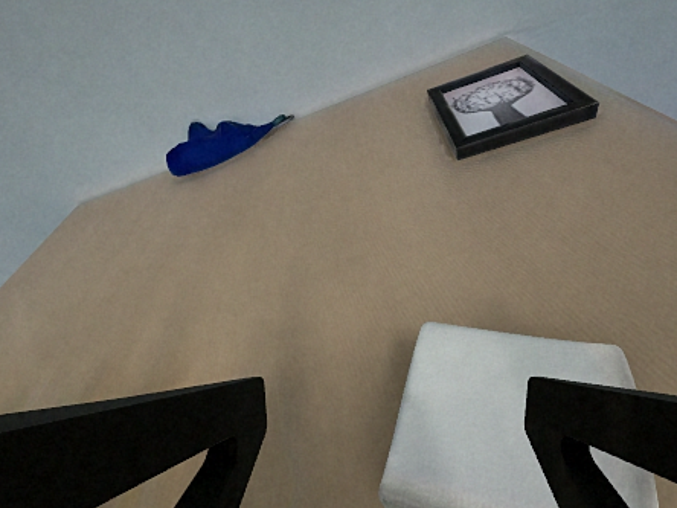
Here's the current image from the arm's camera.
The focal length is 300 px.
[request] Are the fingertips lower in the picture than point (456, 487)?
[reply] No.
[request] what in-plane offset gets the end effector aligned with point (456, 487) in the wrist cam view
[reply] Right 28 mm, down 64 mm.
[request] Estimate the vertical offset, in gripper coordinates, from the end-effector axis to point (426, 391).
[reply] Down 39 mm.
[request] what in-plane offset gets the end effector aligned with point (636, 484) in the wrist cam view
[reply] Right 86 mm, down 46 mm.
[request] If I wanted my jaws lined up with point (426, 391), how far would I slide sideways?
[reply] Right 19 mm.
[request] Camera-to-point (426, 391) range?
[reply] 154 mm.
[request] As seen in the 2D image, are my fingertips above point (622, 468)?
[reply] Yes.
